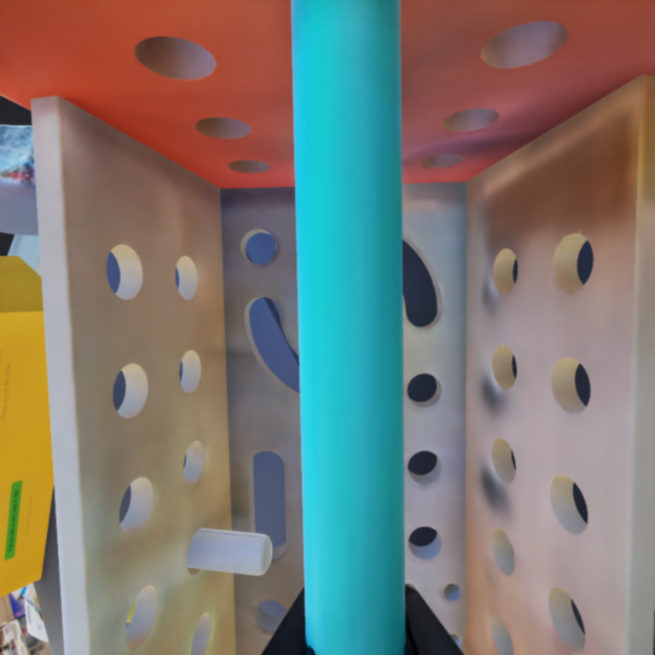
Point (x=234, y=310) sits 18.7 centimeters from the camera.
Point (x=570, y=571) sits 12.3 centimeters from the camera.
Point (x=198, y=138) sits 12.8 centimeters from the camera.
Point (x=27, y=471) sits 48.0 centimeters from the camera.
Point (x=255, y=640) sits 19.7 centimeters from the camera.
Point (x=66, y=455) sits 10.6 centimeters from the camera.
